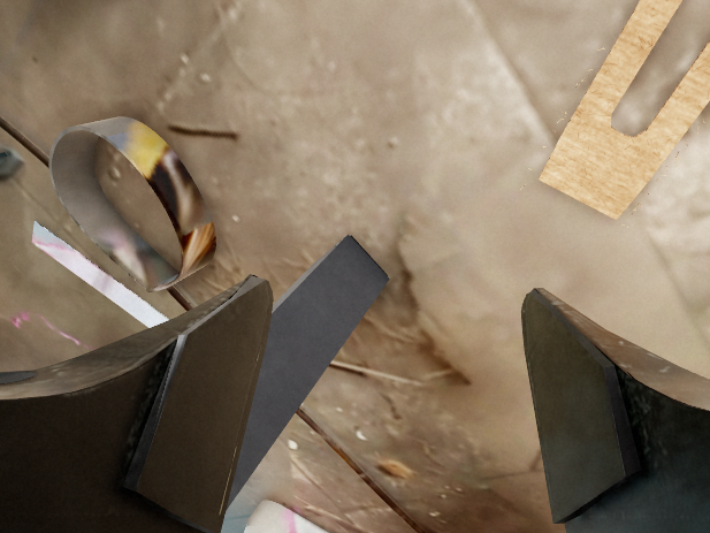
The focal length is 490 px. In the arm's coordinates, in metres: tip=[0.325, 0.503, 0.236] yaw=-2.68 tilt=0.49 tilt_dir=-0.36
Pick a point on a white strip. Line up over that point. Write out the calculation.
White strip: pixel (138, 305)
Going straight down, the gripper lands at: (500, 129)
Error right in the picture ≈ -0.311 m
Error up in the picture ≈ -0.217 m
Picture right, in the arm's axes = (cos(yaw), sin(yaw)) = (cos(-2.68), sin(-2.68)) = (-0.895, -0.445)
Picture up, in the arm's axes = (-sin(yaw), cos(yaw)) = (0.445, -0.895)
Move = error right × picture right + error up × picture up = -0.311 × (-0.895, -0.445) + (-0.217) × (0.445, -0.895) = (0.182, 0.333) m
Target = tip + move = (0.325, 0.503) + (0.182, 0.333) = (0.507, 0.836) m
Distance to move = √(0.182² + 0.333²) = 0.379 m
Lined up before the move (within 0.02 m)? 0.379 ≥ 0.02, so no
